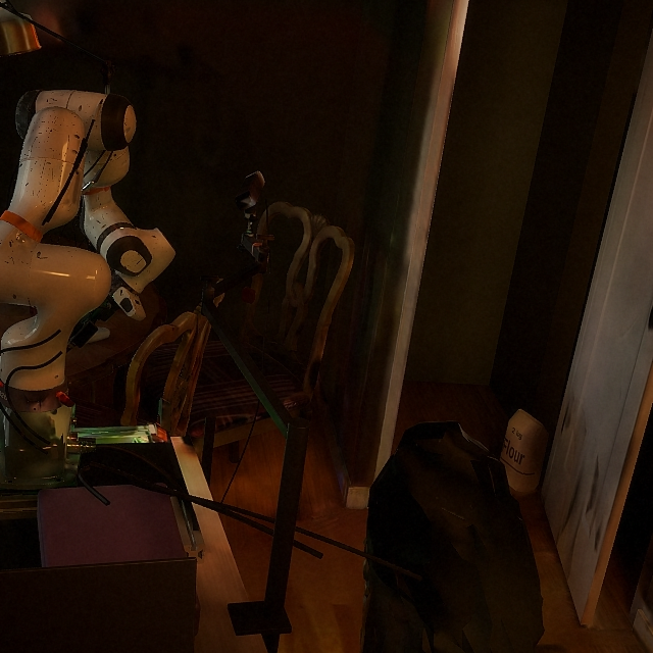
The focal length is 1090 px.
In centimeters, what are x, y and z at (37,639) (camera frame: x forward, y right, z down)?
(134.4, -35.8, 38.7)

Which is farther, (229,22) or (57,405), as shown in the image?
(229,22)

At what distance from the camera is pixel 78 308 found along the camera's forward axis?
6.069 ft

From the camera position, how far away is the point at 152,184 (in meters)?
3.95

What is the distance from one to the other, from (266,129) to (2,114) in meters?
0.92

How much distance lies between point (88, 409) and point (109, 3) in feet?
5.06

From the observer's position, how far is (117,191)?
3.94 metres

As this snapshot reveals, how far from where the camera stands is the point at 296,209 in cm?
327.7

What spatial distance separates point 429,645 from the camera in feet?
6.79

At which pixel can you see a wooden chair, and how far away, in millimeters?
[277, 372], 3246 millimeters

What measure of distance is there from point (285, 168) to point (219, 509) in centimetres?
233.5

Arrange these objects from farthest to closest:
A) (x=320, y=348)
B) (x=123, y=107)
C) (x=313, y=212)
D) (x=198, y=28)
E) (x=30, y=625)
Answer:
(x=313, y=212), (x=198, y=28), (x=320, y=348), (x=123, y=107), (x=30, y=625)

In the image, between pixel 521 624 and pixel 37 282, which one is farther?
pixel 521 624

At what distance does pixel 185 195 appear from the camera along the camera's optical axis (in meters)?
3.98

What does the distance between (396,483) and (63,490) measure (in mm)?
622

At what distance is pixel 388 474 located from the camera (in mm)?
2085

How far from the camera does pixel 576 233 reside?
371.3 centimetres

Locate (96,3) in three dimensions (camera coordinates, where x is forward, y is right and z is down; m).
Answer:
(3.676, -0.778, -1.093)
